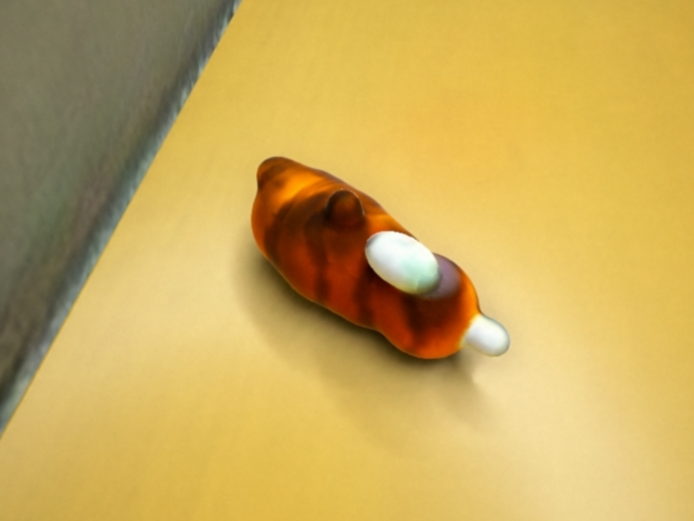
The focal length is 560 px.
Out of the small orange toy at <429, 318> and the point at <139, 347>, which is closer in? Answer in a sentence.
Between the small orange toy at <429, 318> and the point at <139, 347>, the one more in the foreground is the small orange toy at <429, 318>.
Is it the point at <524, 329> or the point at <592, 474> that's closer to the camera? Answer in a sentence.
Of the two, the point at <524, 329> and the point at <592, 474>, the one nearest the camera is the point at <592, 474>.
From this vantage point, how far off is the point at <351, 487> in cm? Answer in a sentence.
The z-distance from the camera to the point at <351, 487> is 12.5 cm.
